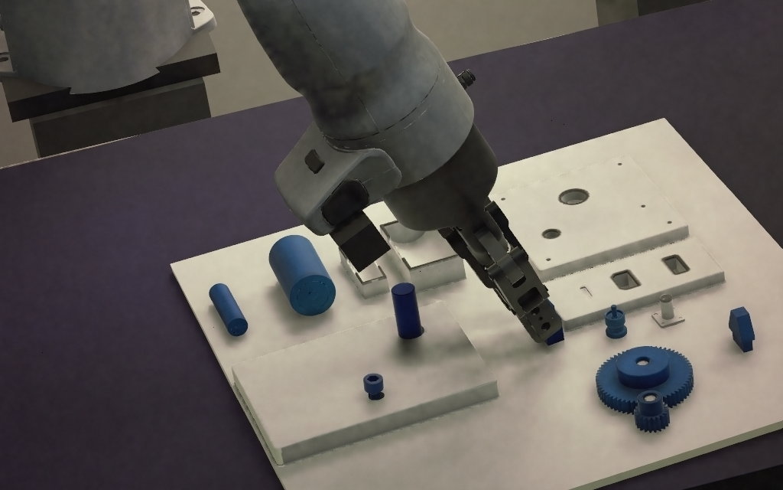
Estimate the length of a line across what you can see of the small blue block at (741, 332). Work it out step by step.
Actual size ≈ 2.9 cm
Endpoints: (736, 308), (746, 352)
Apparent size = √((746 - 736)² + (352 - 308)²) = 45 px
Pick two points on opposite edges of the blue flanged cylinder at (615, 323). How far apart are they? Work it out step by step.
Actual size ≈ 2.3 cm
Endpoints: (614, 304), (616, 339)
Apparent size = √((616 - 614)² + (339 - 304)²) = 35 px
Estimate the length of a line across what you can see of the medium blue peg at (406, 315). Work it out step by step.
Actual size ≈ 3.8 cm
Endpoints: (401, 283), (411, 339)
Apparent size = √((411 - 401)² + (339 - 283)²) = 57 px
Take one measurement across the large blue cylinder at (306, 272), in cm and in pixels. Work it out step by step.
Actual size ≈ 3.3 cm
Endpoints: (281, 286), (323, 264)
Apparent size = √((323 - 281)² + (286 - 264)²) = 47 px
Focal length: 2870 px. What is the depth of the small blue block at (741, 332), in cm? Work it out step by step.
Depth = focal length × actual size / apparent size = 2870 × 2.9 / 45 = 185.0 cm
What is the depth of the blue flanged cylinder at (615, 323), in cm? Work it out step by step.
Depth = focal length × actual size / apparent size = 2870 × 2.3 / 35 = 188.6 cm
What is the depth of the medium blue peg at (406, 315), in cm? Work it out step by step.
Depth = focal length × actual size / apparent size = 2870 × 3.8 / 57 = 191.3 cm
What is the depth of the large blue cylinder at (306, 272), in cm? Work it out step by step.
Depth = focal length × actual size / apparent size = 2870 × 3.3 / 47 = 201.5 cm
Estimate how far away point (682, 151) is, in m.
2.081
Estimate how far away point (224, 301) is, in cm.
197.2
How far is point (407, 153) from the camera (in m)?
1.752
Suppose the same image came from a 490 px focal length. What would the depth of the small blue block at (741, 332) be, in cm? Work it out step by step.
Depth = focal length × actual size / apparent size = 490 × 2.9 / 45 = 31.6 cm
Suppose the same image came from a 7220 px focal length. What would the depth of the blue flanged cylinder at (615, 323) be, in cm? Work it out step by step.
Depth = focal length × actual size / apparent size = 7220 × 2.3 / 35 = 474.5 cm
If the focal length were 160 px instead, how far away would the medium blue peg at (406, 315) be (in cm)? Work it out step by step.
Depth = focal length × actual size / apparent size = 160 × 3.8 / 57 = 10.7 cm
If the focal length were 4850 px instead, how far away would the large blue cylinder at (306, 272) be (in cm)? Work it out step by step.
Depth = focal length × actual size / apparent size = 4850 × 3.3 / 47 = 340.5 cm
